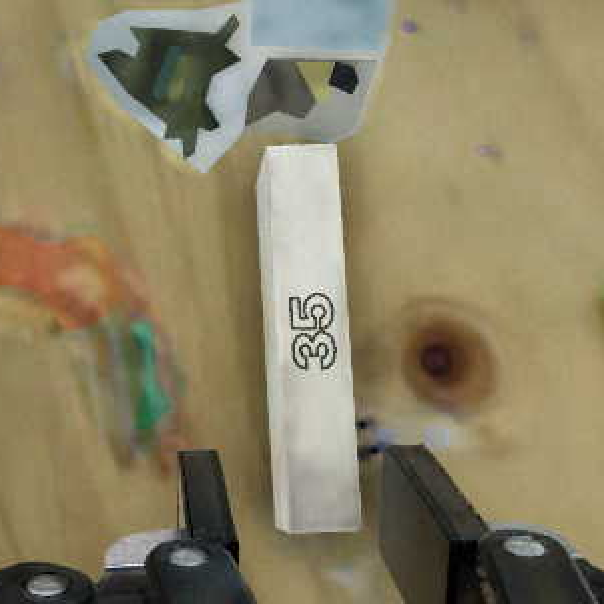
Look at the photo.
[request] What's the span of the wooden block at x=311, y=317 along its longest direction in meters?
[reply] around 0.075 metres
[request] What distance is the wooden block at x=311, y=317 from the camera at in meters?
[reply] around 0.182 metres
